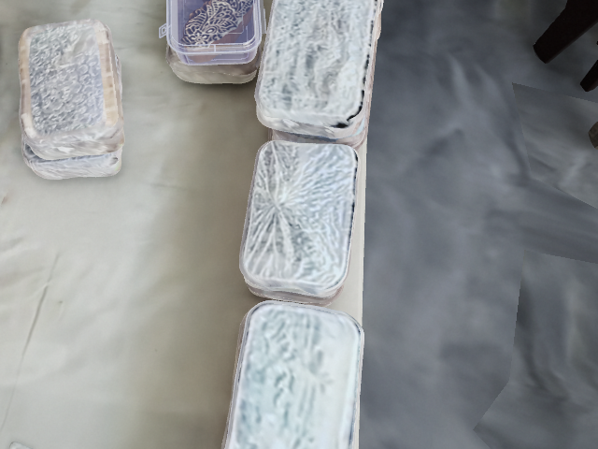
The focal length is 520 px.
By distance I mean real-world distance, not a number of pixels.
[INFO] distance the point at (108,253) to the point at (155,272): 2.0 inches
[INFO] distance the point at (193,183) to the point at (250,267): 6.0 inches
[INFO] distance the point at (32,207) to the point at (309,192): 11.6 inches
[INFO] proximity winner the point at (193,183) vs the point at (309,192): the point at (309,192)
[INFO] depth of the point at (108,253): 20.6 inches
